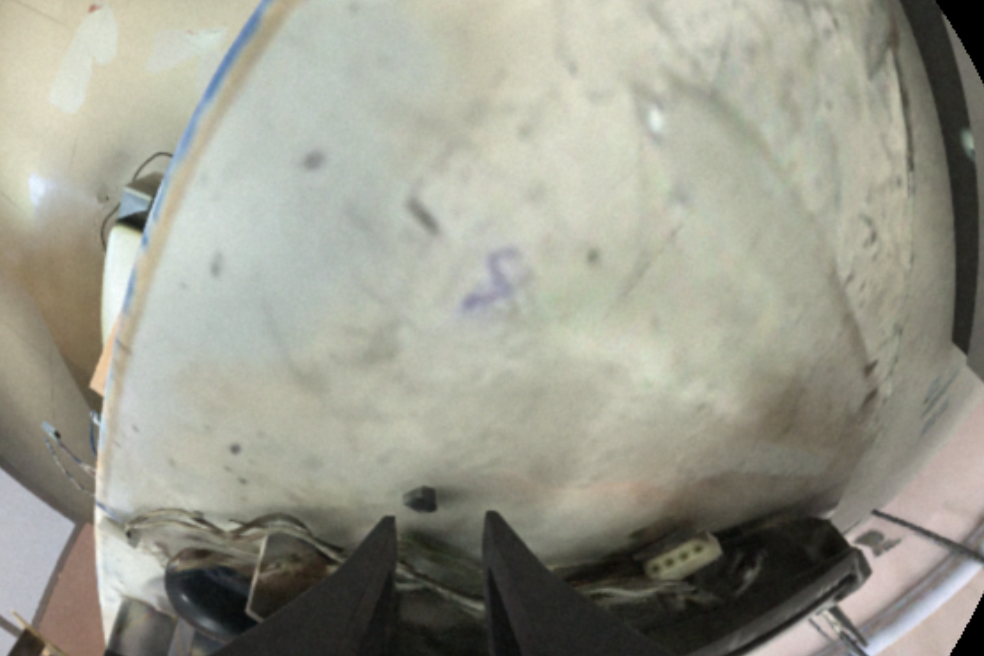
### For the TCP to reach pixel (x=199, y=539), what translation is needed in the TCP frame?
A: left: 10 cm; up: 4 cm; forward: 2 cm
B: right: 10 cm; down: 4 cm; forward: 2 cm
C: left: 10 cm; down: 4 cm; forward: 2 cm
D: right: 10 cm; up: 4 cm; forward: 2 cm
C

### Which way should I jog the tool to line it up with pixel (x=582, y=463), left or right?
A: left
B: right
B

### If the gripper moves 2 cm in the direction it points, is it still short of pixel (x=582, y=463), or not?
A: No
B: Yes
A

